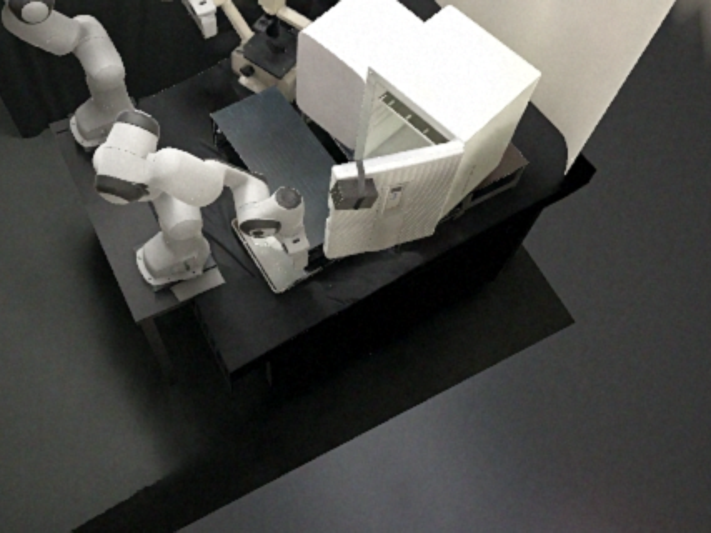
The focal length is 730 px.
Depth ordering question: the white incubator seen at (432, 104) in front of the point at (338, 99) relative to the camera? Format: JSON
Answer: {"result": true}
Estimate depth: the point at (497, 24). Measure in centimeters. Format: JSON
Answer: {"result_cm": 267}
How far is the white incubator seen at (432, 104) away from the point at (145, 507), in centimeters? Format: JSON
Answer: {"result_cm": 180}
